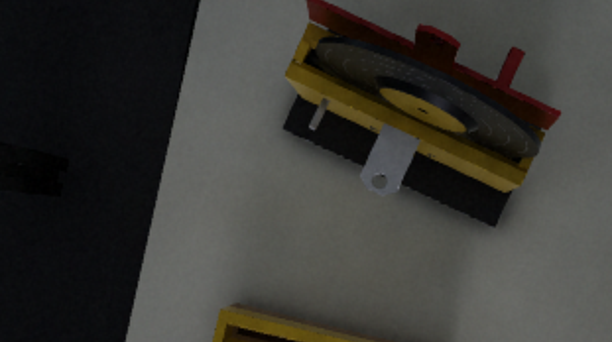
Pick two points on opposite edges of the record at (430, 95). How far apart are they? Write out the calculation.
True size ≈ 14.4 cm
Edges: (318, 39), (538, 149)
Size in the image = √((538 - 318)² + (149 - 39)²) = 246 px
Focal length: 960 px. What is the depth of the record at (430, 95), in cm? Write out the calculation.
Distance = focal length × true size / size in the image = 960 × 14.4 / 246 = 56.2 cm
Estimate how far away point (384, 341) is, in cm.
72.3
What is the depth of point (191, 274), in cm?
73.7
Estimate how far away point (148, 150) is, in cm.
73.5
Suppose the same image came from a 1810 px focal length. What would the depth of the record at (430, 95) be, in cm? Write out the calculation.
Distance = focal length × true size / size in the image = 1810 × 14.4 / 246 = 106.0 cm
